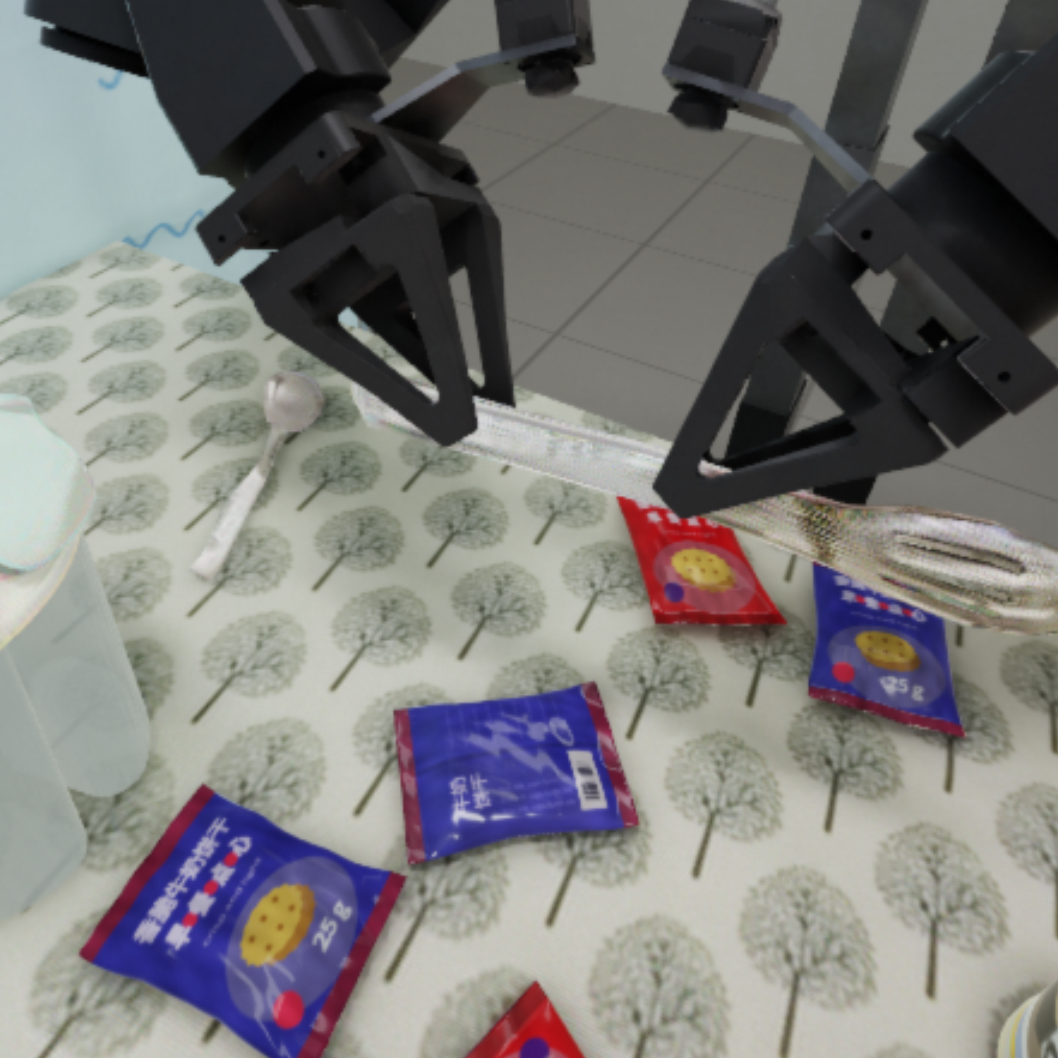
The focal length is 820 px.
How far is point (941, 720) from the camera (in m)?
0.39
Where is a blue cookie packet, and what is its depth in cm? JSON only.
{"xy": [188, 912], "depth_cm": 30.0}
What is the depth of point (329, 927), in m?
0.30
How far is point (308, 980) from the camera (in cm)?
28.8
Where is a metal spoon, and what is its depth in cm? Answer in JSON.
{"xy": [303, 401], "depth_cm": 55.9}
